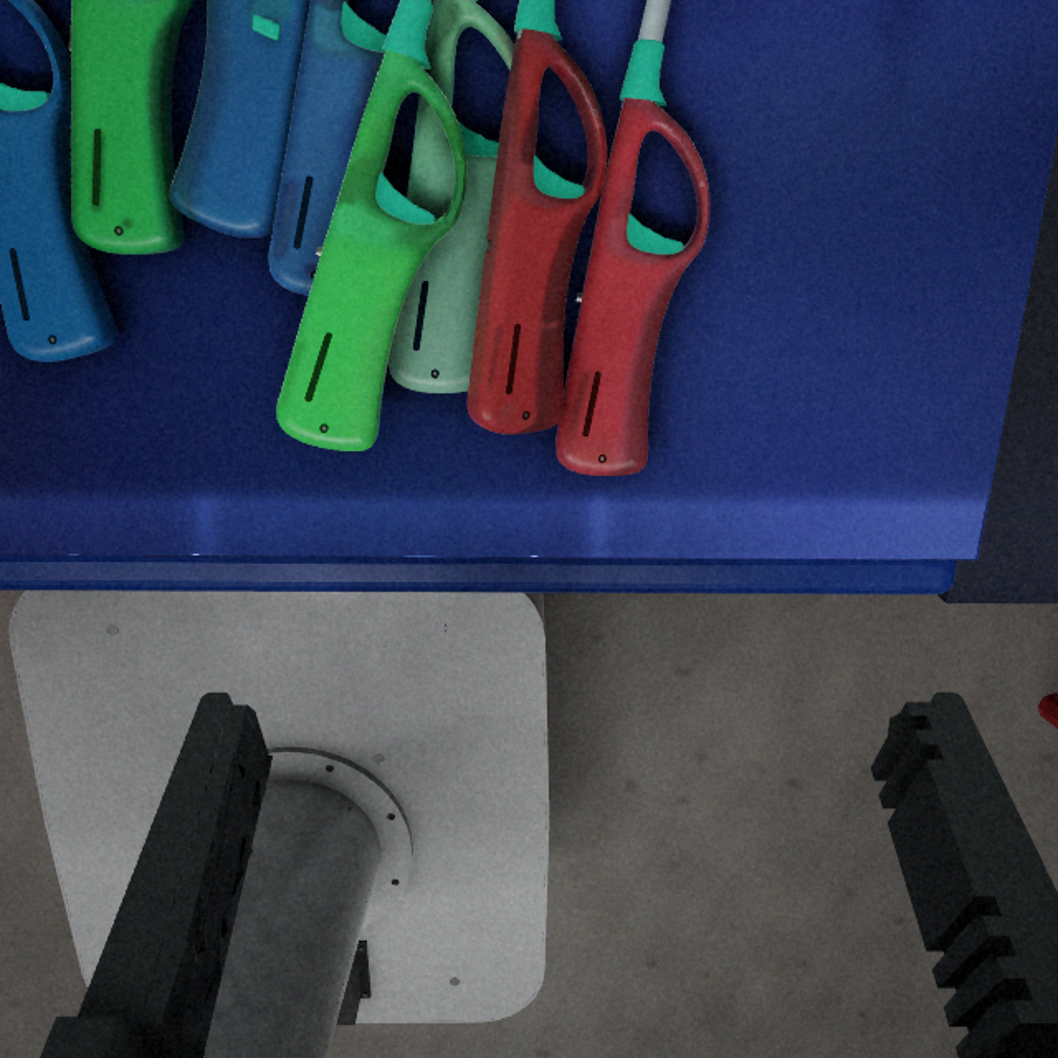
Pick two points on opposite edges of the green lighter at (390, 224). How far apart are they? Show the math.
True size ≈ 13.6 cm
Endpoints: (319, 447), (436, 84)
Apparent size = √((436 − 319)² + (447 − 84)²) = 381 px
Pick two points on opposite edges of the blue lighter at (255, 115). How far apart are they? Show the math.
True size ≈ 3.4 cm
Endpoints: (195, 106), (290, 121)
Apparent size = √((290 − 195)² + (121 − 106)²) = 96 px
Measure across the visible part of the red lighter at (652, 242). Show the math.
True size ≈ 4.0 cm
Endpoints: (595, 230), (698, 252)
Apparent size = √((698 − 595)² + (252 − 230)²) = 105 px
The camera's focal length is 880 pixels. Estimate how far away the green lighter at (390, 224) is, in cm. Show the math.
Depth = focal length × true size / apparent size = 880 × 13.6 / 381 = 31.4 cm
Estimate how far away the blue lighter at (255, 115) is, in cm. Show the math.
Depth = focal length × true size / apparent size = 880 × 3.4 / 96 = 31.2 cm
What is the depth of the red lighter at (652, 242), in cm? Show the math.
Depth = focal length × true size / apparent size = 880 × 4.0 / 105 = 33.5 cm
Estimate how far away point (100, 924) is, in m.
1.004
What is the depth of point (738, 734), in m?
1.295
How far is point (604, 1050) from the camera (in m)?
1.496
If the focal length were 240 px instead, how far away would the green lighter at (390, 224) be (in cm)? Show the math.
Depth = focal length × true size / apparent size = 240 × 13.6 / 381 = 8.6 cm
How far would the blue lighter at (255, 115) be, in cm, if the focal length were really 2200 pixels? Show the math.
Depth = focal length × true size / apparent size = 2200 × 3.4 / 96 = 77.9 cm
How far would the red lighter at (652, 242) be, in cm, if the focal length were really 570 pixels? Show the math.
Depth = focal length × true size / apparent size = 570 × 4.0 / 105 = 21.7 cm
